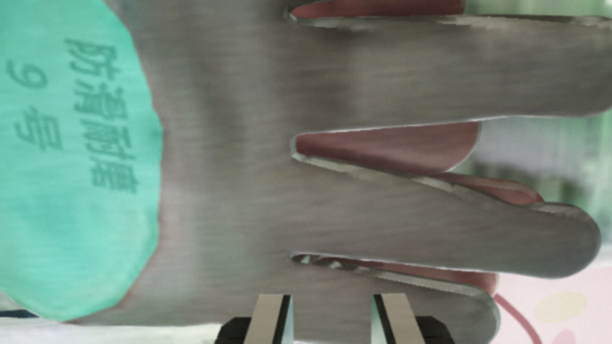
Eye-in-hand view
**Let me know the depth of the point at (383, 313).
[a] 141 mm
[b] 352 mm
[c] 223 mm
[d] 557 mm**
[a] 141 mm

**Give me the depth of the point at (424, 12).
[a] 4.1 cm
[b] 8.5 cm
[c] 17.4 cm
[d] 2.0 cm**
[c] 17.4 cm

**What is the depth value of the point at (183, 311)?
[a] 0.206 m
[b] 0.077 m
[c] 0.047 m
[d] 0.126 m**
[a] 0.206 m

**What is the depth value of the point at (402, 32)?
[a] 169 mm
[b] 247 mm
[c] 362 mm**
[a] 169 mm

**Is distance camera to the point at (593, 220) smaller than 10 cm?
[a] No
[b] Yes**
[a] No

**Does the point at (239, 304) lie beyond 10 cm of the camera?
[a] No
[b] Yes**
[b] Yes

